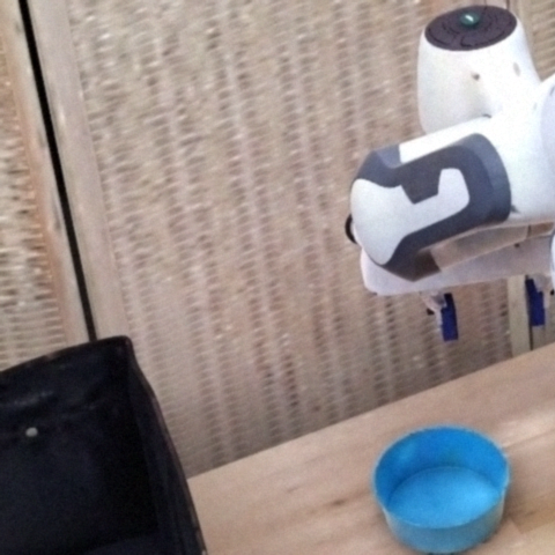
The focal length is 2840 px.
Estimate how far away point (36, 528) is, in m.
2.426
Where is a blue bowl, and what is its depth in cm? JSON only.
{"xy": [454, 489], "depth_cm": 248.5}
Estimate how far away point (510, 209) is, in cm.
186.7
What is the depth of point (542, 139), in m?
1.812
